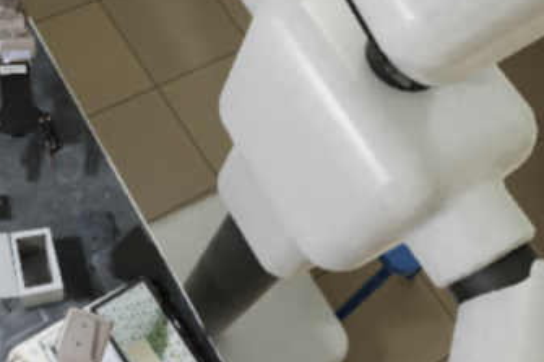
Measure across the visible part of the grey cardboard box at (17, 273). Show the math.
True size ~ 10.6 cm
Endpoints: (13, 232), (22, 308)
Size in the image = sqrt((22 - 13)**2 + (308 - 232)**2) = 77 px
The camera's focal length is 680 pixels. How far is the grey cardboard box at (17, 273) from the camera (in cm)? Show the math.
Depth = focal length * true size / size in the image = 680 * 10.6 / 77 = 93.6 cm
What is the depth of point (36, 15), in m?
2.058
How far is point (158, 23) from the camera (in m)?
2.127
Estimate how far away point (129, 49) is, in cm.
206.6
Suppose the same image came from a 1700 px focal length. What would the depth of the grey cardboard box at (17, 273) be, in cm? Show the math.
Depth = focal length * true size / size in the image = 1700 * 10.6 / 77 = 234.0 cm
